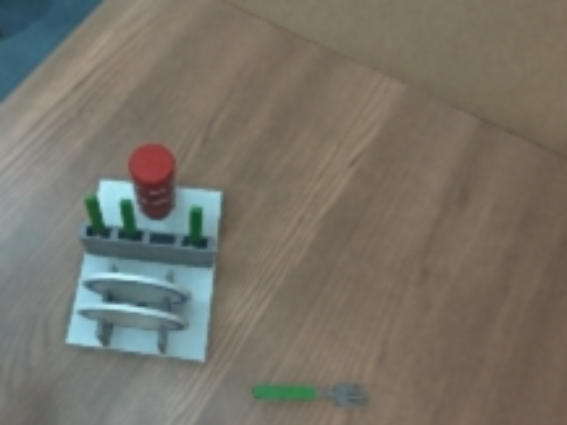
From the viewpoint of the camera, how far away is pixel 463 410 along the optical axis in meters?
0.569

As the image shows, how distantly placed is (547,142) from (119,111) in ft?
1.735

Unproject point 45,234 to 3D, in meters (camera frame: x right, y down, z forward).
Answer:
(-0.282, 0.026, 0.564)

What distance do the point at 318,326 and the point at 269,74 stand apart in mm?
343

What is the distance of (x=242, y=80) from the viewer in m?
0.706

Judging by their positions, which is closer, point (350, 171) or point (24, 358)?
point (24, 358)

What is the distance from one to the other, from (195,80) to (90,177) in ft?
0.654

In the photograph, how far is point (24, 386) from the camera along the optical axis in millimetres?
491

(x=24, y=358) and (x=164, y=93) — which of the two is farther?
(x=164, y=93)

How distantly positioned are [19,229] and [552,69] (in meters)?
0.616

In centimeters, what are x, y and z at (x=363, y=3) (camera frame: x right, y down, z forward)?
(8.5, -25.3, 66.8)

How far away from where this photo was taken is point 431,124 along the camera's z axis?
2.361 ft

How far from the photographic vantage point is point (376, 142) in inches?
27.34

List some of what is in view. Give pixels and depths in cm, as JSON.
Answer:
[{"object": "fork", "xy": [263, 394], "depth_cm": 52.9}]

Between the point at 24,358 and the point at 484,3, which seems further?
the point at 484,3

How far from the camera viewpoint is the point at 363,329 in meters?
0.586

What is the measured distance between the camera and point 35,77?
2.151ft

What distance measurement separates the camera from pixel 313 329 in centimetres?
57.6
